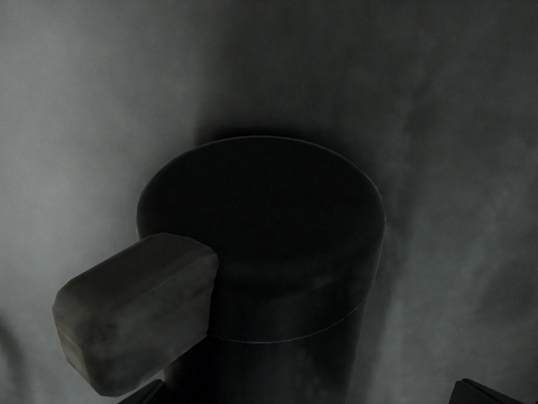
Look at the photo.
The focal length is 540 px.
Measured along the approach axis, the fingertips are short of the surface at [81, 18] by 1.8 centimetres.
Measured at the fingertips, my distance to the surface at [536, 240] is 6.3 centimetres.
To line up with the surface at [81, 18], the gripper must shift left.
